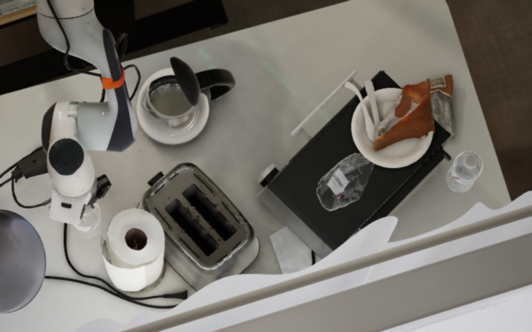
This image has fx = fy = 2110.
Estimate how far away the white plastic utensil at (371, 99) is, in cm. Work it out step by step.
Real size ~ 9.9 cm
Edge pixels: (367, 80), (378, 125)
Apparent size = sqrt((378 - 367)**2 + (125 - 80)**2) = 46 px
Distance from the camera = focal length * real size / apparent size = 2110 * 9.9 / 46 = 454.1 cm
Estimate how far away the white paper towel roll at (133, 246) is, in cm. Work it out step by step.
Real size ~ 11.4 cm
Edge pixels: (108, 246), (164, 246)
Apparent size = 164 - 108 = 56 px
Distance from the camera = focal length * real size / apparent size = 2110 * 11.4 / 56 = 429.5 cm
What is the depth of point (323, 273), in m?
2.97
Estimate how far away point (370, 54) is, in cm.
469.6
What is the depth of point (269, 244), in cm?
459.4
